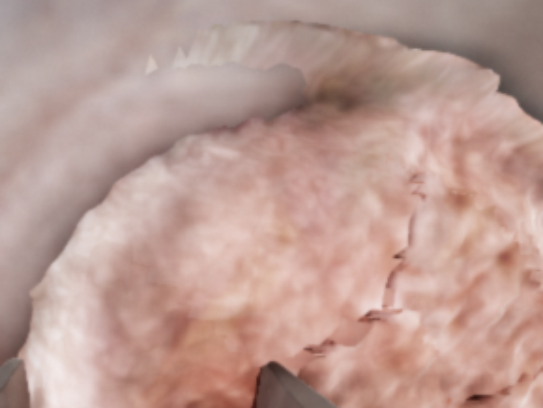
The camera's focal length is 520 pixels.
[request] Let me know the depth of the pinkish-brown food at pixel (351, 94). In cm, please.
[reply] 13.7 cm
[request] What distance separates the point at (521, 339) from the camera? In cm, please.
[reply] 12.6 cm
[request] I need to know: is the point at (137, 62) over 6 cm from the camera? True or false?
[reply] True
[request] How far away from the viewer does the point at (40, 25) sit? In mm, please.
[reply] 72 mm
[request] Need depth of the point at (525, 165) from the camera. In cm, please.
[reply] 12.9 cm
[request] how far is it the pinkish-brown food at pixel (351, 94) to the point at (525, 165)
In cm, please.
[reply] 5.1 cm
